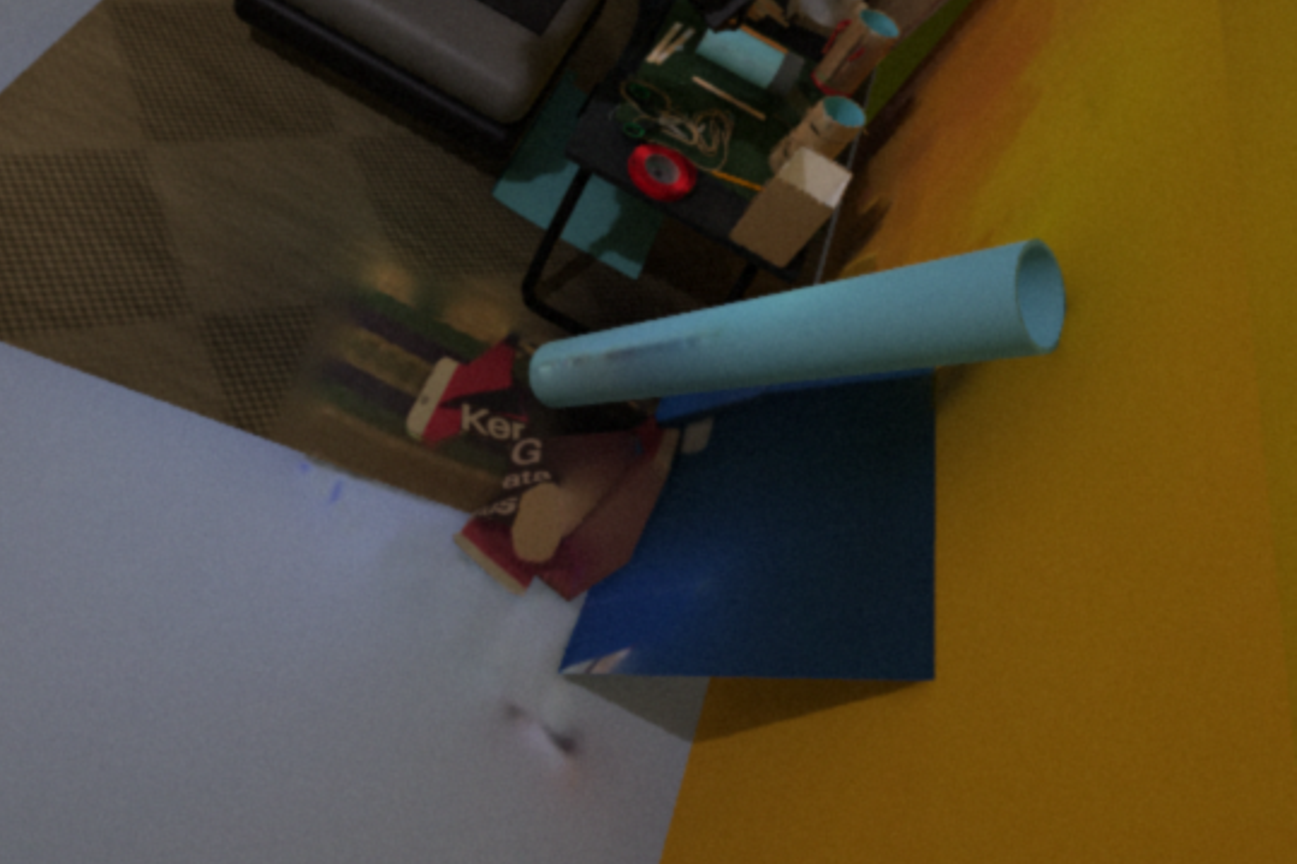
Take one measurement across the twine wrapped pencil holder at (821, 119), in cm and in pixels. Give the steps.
True size ≈ 12.4 cm
Edge pixels: (780, 142), (866, 117)
Size in pixels = sqrt((866 - 780)^2 + (142 - 117)^2) = 90 px
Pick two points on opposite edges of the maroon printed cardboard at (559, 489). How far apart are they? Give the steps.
True size ≈ 20.8 cm
Edge pixels: (510, 459), (639, 538)
Size in pixels = sqrt((639 - 510)^2 + (538 - 459)^2) = 151 px
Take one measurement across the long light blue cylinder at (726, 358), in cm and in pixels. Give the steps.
True size ≈ 66.7 cm
Edge pixels: (536, 397), (1065, 291)
Size in pixels = sqrt((1065 - 536)^2 + (397 - 291)^2) = 540 px
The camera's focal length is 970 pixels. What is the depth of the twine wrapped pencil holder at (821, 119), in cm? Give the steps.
Distance = focal length * true size / size in pixels = 970 * 12.4 / 90 = 133.6 cm
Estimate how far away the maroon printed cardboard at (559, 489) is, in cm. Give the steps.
Distance = focal length * true size / size in pixels = 970 * 20.8 / 151 = 133.6 cm
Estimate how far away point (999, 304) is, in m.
0.860
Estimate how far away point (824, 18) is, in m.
1.654
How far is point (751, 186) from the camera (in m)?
1.432
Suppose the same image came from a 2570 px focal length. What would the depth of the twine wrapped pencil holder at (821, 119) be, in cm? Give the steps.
Distance = focal length * true size / size in pixels = 2570 * 12.4 / 90 = 354.1 cm
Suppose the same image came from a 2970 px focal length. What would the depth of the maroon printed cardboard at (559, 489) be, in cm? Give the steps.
Distance = focal length * true size / size in pixels = 2970 * 20.8 / 151 = 409.1 cm
